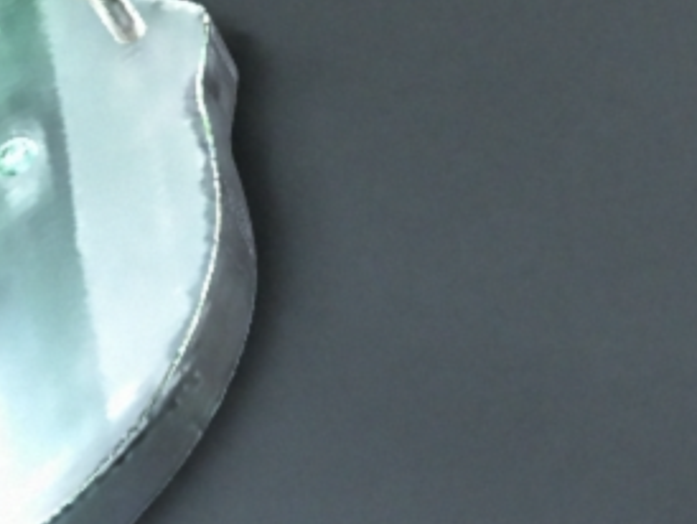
### What's the 3D distance the spot at (683, 352) to the spot at (296, 237)? A rough figure will do. Tell me briefly.
Roughly 9 cm.

### What's the as-the-crow-flies distance from the spot at (311, 192) to the spot at (143, 181)? A rough figure will do. Tell me briefly.
Looks like 4 cm.

### Say the depth of the spot at (644, 189). A rough figure will do. Tell me briefly.
The camera is 28 cm from the spot at (644, 189).

